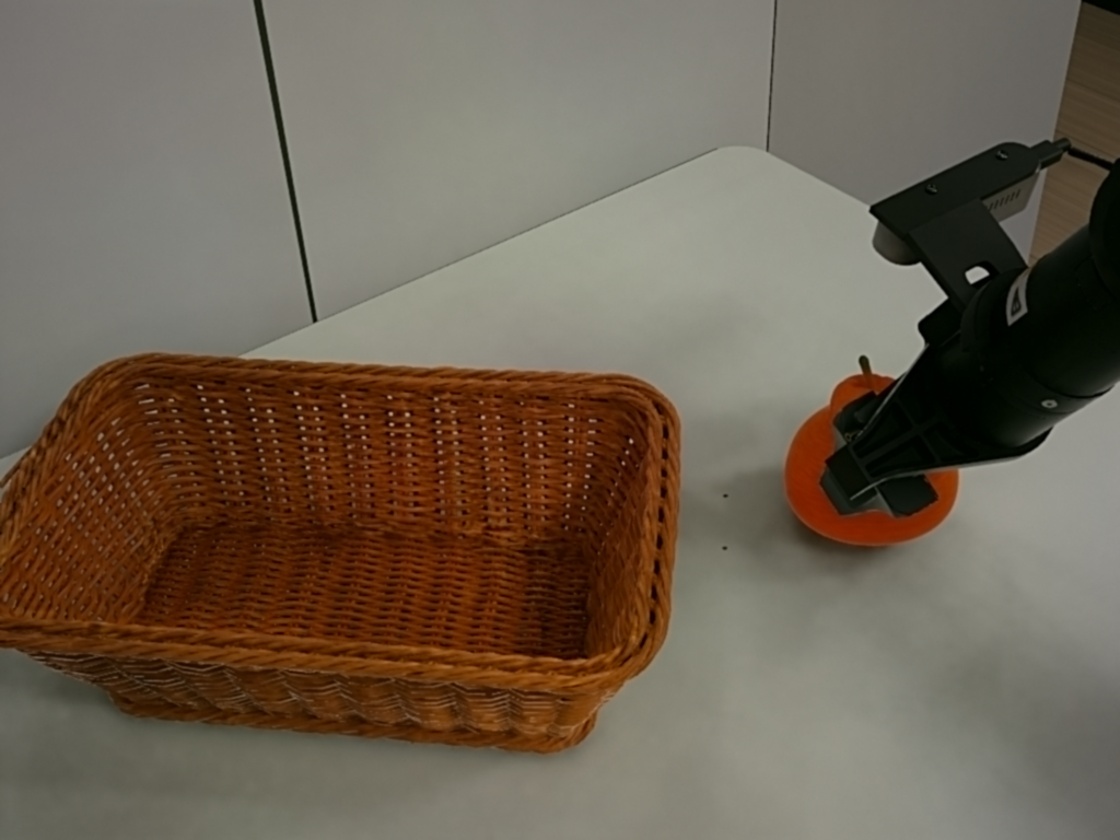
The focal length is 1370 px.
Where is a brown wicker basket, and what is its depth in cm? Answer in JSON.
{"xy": [511, 702], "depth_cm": 56.1}
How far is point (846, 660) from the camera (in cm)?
65.1
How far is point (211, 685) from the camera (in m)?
0.58
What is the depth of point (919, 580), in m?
0.69
